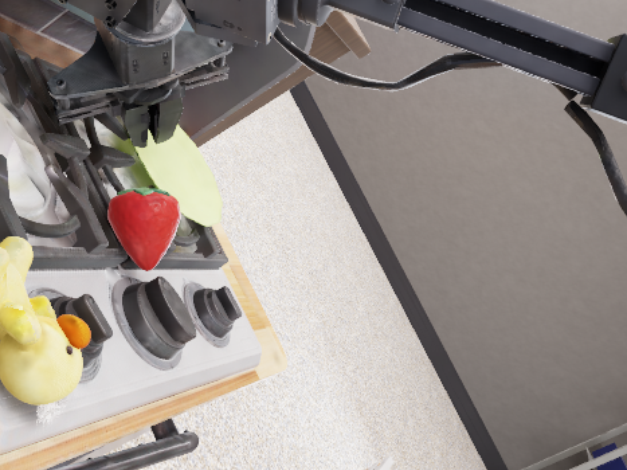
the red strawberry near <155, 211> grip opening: 4.0 centimetres
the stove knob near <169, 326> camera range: 42.0 centimetres
